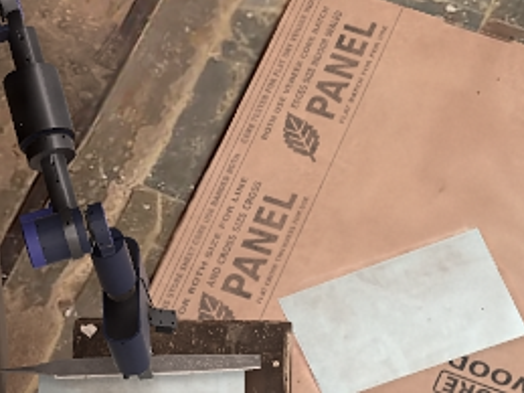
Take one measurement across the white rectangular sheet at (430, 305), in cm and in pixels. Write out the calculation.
Real span ~ 33.2 cm
Edge pixels: (302, 352), (503, 280)
Span in pixels = sqrt((503 - 302)**2 + (352 - 280)**2) = 214 px
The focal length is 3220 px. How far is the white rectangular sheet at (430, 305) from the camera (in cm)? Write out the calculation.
Distance = focal length * real span / span in pixels = 3220 * 33.2 / 214 = 499.6 cm
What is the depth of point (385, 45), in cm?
519.9
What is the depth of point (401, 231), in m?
4.98
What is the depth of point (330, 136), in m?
5.08
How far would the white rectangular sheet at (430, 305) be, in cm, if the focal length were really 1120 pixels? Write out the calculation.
Distance = focal length * real span / span in pixels = 1120 * 33.2 / 214 = 173.8 cm
